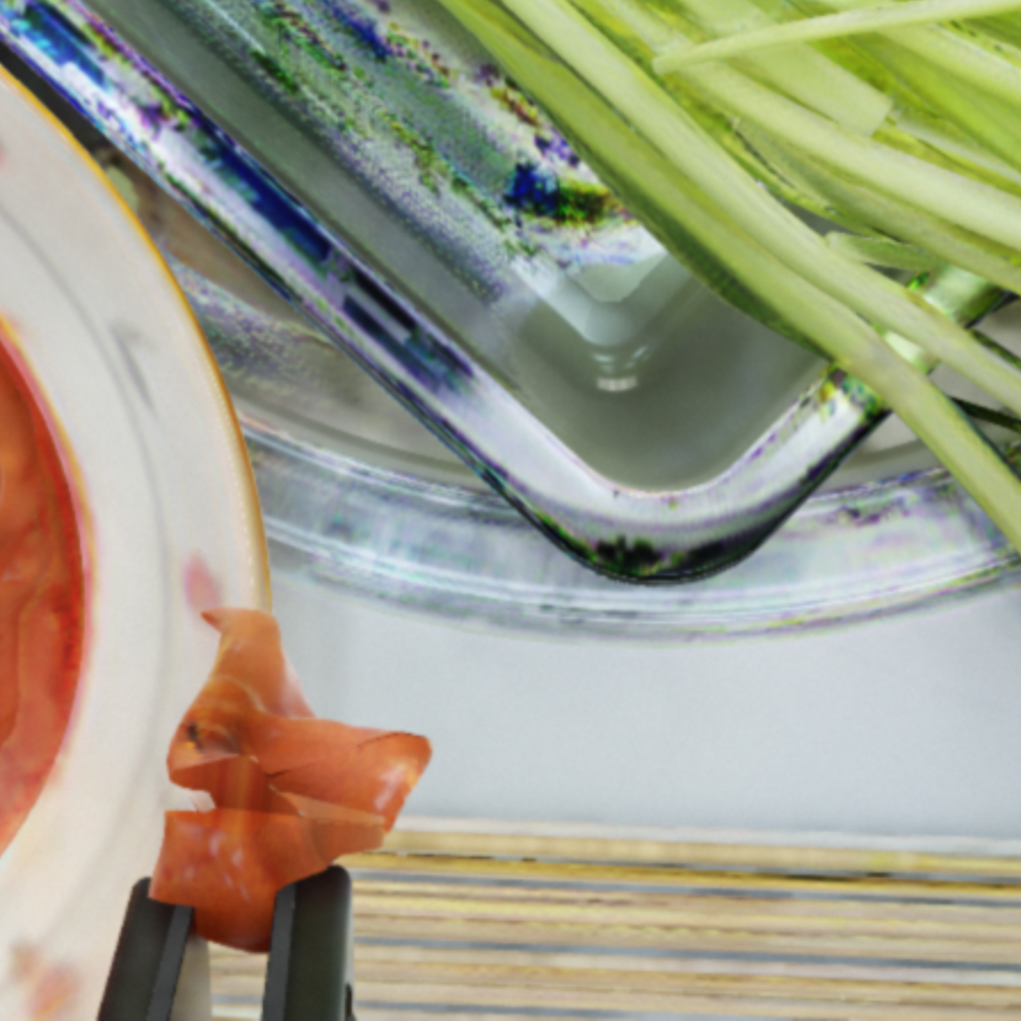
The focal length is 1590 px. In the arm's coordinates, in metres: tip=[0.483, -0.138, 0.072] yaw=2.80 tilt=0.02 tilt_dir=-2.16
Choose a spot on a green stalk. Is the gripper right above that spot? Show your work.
Green stalk: pixel (585, 124)
Spot straight below the gripper: (295, 613)
Gap right in the image ≈ 0.051 m
Gap up in the image ≈ 0.088 m
Image right, in the arm's axes = (cos(yaw), sin(yaw)) = (cos(2.80), sin(2.80)) = (-0.942, 0.335)
Image up, in the arm's axes = (-sin(yaw), cos(yaw)) = (-0.335, -0.942)
Move = gap right × image right + gap up × image up = 0.051 × (-0.942, 0.335) + 0.088 × (-0.335, -0.942) = (-0.078, -0.066) m
Goal = tip + move = (0.483, -0.138) + (-0.078, -0.066) = (0.405, -0.204) m
Distance to move = √((-0.078)² + (-0.066)²) = 0.102 m
Lined up (within 0.02 m)? 0.102 ≥ 0.02, so no
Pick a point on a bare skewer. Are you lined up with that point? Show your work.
Bare skewer: pixel (524, 992)
Spot straight below the gripper: (295, 613)
Gap right in the image ≈ 0.042 m
Gap up in the image ≈ -0.075 m
Image right, in the arm's axes = (cos(yaw), sin(yaw)) = (cos(2.80), sin(2.80)) = (-0.942, 0.335)
Image up, in the arm's axes = (-sin(yaw), cos(yaw)) = (-0.335, -0.942)
Move = gap right × image right + gap up × image up = 0.042 × (-0.942, 0.335) + (-0.075) × (-0.335, -0.942) = (-0.014, 0.085) m
Goal = tip + move = (0.483, -0.138) + (-0.014, 0.085) = (0.469, -0.053) m
Distance to move = √((-0.014)² + 0.085²) = 0.086 m
Lined up (within 0.02 m)? 0.086 ≥ 0.02, so no
